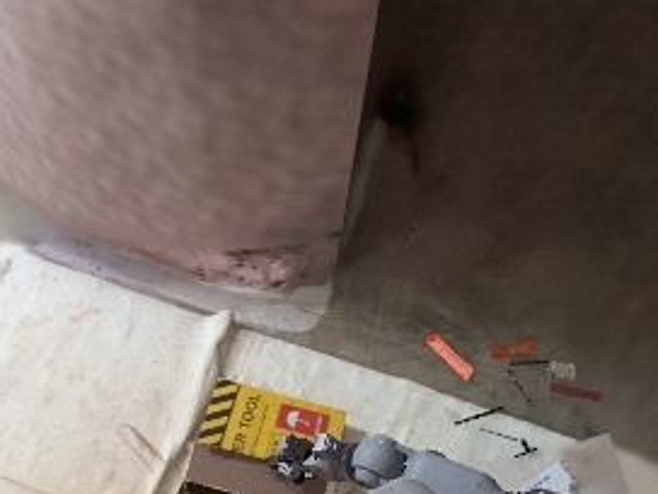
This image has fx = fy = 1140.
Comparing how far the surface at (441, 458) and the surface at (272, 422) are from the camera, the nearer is the surface at (441, 458).
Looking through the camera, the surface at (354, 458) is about 7 feet away.
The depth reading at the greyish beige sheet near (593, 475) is 8 feet.
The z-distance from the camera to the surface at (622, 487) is 8 feet.
